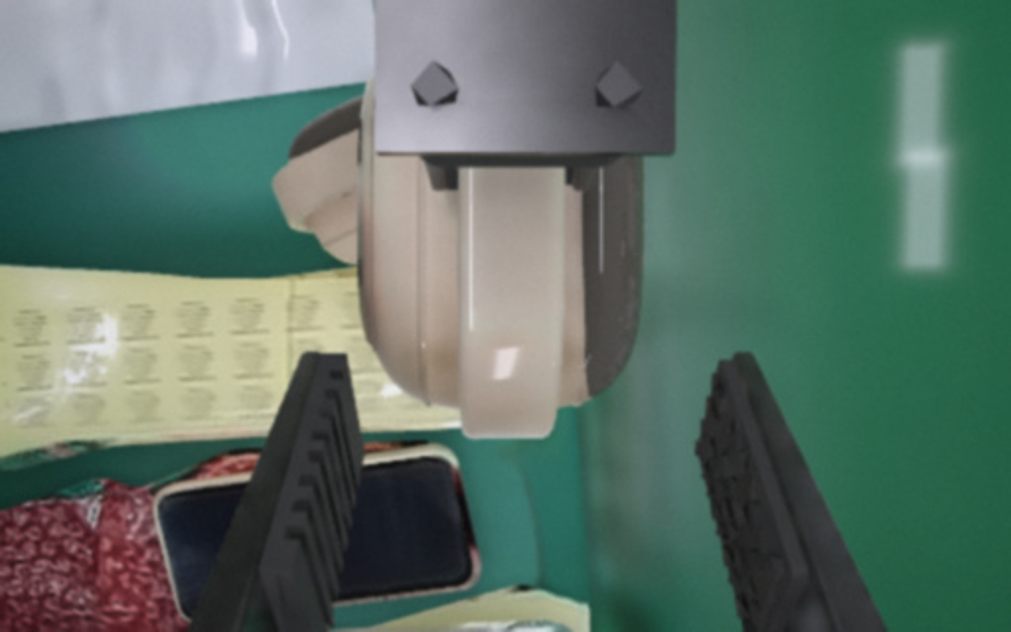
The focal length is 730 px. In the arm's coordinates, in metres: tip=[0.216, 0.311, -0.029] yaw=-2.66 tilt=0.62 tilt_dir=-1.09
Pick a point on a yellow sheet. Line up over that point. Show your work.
Yellow sheet: at (532, 607)
Where the gripper would land: (522, 387)
Offset right in the image ≈ 0.014 m
Offset up in the image ≈ -0.168 m
Image right, in the arm's axes = (cos(yaw), sin(yaw)) = (cos(-2.66), sin(-2.66)) = (-0.886, -0.463)
Image up, in the arm's axes = (-sin(yaw), cos(yaw)) = (0.463, -0.886)
Move = offset right × image right + offset up × image up = 0.014 × (-0.886, -0.463) + (-0.168) × (0.463, -0.886) = (-0.090, 0.142) m
New position = tip + move = (0.216, 0.311) + (-0.090, 0.142) = (0.126, 0.453) m
Distance to move = √((-0.090)² + 0.142²) = 0.168 m
Already lined up (within 0.02 m)? 0.168 ≥ 0.02, so no
